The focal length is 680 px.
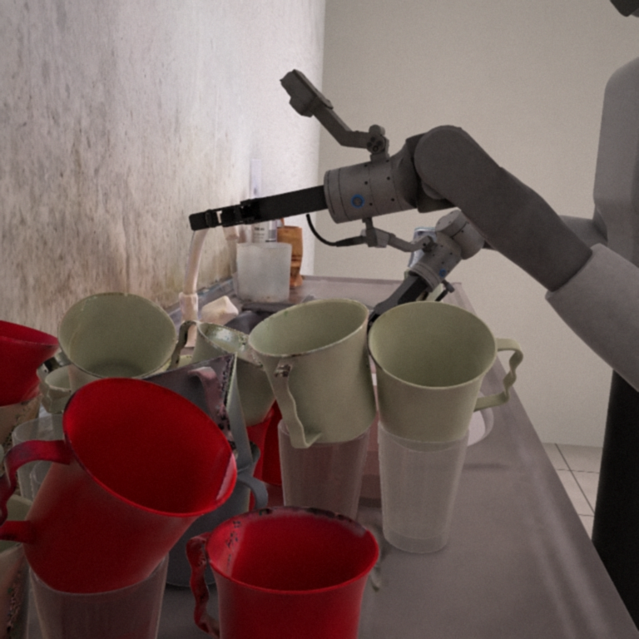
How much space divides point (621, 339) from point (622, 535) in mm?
450

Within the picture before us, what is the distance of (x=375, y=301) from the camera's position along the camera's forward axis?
157.7 centimetres

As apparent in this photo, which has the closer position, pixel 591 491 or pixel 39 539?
pixel 39 539

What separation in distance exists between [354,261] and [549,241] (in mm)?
2429

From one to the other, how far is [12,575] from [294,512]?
150 millimetres

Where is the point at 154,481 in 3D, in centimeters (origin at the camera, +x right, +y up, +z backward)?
(-9.2, -9.0, -37.6)

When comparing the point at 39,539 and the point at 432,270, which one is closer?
the point at 39,539

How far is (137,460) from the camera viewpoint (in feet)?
1.231

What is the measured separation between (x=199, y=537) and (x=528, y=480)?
37.5cm

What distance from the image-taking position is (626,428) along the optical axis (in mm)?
936

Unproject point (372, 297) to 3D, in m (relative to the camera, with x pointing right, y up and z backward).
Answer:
(0.127, 0.053, -1.632)

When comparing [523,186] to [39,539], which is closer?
[39,539]

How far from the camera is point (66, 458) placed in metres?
0.297

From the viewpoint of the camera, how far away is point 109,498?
289mm

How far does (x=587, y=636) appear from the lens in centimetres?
41.4

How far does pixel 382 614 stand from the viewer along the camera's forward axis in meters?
0.433

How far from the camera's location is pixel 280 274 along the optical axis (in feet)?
4.930
